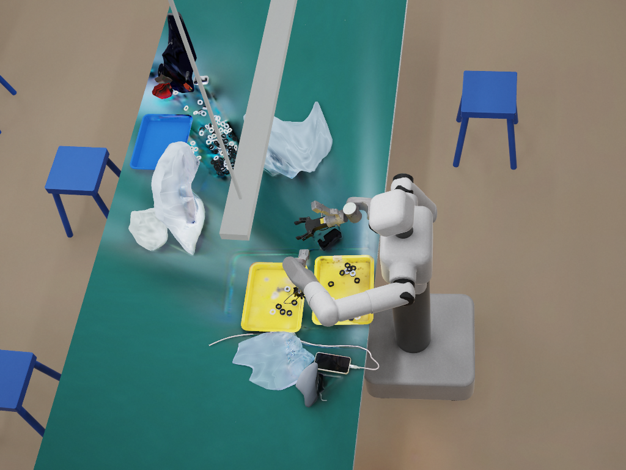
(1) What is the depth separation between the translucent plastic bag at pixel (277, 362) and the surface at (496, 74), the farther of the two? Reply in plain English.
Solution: by 1.02 m
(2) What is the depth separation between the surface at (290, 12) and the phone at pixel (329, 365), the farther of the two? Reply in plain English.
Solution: by 0.81 m
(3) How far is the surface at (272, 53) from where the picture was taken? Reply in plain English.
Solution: Maybe 2.80 m.
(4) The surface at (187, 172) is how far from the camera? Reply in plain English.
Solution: Looks like 4.13 m.
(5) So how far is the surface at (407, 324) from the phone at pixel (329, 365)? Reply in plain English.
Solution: approx 0.45 m
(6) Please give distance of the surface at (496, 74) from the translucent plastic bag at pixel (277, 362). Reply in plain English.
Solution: Around 2.05 m.
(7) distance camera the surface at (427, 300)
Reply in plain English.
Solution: Its depth is about 3.81 m.
